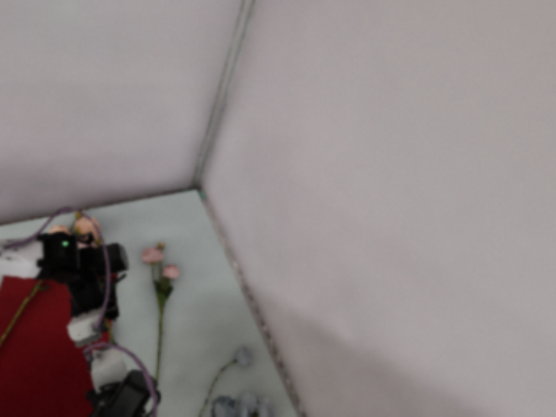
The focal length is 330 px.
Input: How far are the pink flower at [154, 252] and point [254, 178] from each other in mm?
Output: 376 millimeters
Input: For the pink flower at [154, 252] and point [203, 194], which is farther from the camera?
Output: point [203, 194]
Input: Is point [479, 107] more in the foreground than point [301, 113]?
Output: yes
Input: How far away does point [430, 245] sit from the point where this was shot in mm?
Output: 512 millimeters
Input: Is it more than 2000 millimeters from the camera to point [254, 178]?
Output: no
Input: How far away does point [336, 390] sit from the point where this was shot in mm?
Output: 812 millimeters
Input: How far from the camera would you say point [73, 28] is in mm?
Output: 660 millimeters
